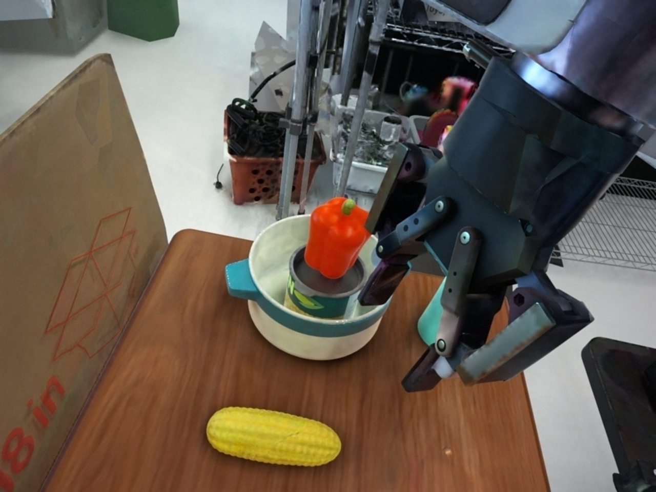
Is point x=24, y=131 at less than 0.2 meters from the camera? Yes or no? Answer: no
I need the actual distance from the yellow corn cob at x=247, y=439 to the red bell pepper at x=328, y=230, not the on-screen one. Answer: 0.152 meters
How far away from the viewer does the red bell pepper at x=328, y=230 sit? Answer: 0.360 meters
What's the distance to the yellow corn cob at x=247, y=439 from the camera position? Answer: 0.321 meters
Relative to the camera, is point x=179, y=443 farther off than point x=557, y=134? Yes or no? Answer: yes
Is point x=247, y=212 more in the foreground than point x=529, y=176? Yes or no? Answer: no
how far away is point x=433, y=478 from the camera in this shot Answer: 0.352 meters
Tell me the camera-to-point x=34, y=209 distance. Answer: 0.322 meters
